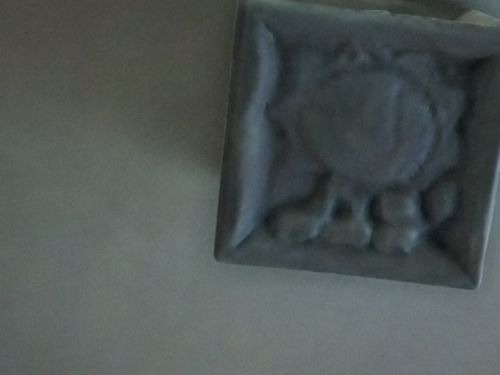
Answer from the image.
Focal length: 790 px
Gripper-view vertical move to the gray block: up
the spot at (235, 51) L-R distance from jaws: left by 2 centimetres
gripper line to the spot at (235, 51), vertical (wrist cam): up by 3 centimetres
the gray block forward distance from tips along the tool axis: 5 centimetres
